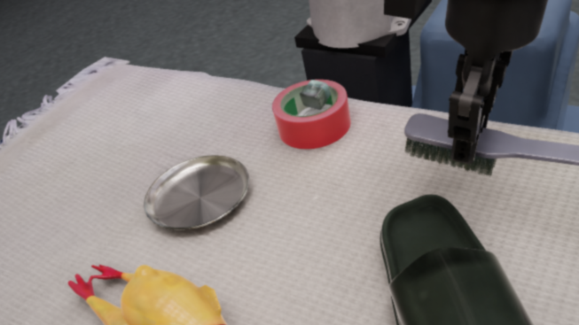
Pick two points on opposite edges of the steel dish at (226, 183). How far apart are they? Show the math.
Real span ≈ 13.7 cm
Edge pixels: (145, 213), (248, 172)
Span in pixels = √((248 - 145)² + (213 - 172)²) = 111 px
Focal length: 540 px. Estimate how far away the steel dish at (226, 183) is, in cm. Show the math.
Distance = focal length × real span / span in pixels = 540 × 13.7 / 111 = 66.6 cm
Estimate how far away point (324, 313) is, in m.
0.533
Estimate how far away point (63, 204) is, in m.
0.732
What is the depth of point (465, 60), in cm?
43.2
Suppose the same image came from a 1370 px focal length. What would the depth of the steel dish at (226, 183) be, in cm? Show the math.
Distance = focal length × real span / span in pixels = 1370 × 13.7 / 111 = 169.1 cm
